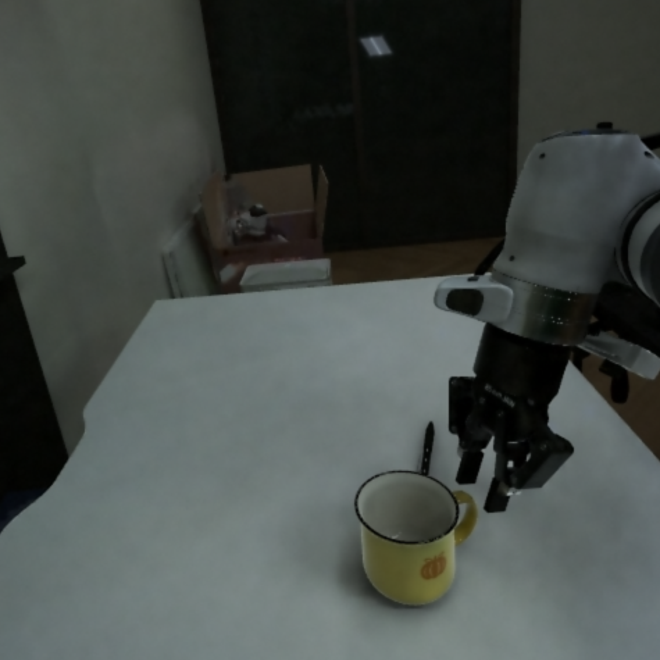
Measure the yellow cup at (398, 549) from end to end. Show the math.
True span ~ 11.8 cm
Endpoints: (381, 593), (429, 476)
Apparent span = sqrt((429 - 381)**2 + (593 - 476)**2) = 126 px
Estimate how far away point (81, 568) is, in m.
0.617
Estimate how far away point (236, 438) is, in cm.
80.6
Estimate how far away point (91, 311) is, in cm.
162.4
